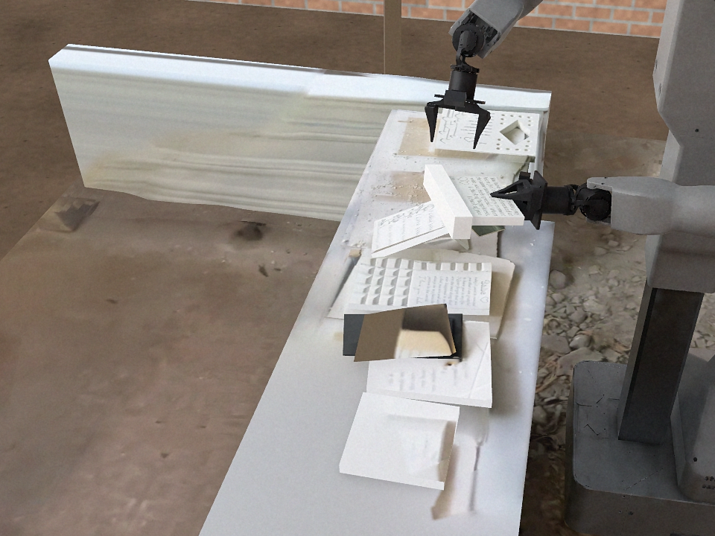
farther from camera (the white plaque at (477, 391) vs pixel (438, 284)) - Pixel (438, 284).
camera depth of pixel (698, 457) - 7.3 ft.
camera depth of pixel (618, 378) - 8.7 ft.
closest between pixel (598, 418) and pixel (692, 80) - Pixel (692, 80).
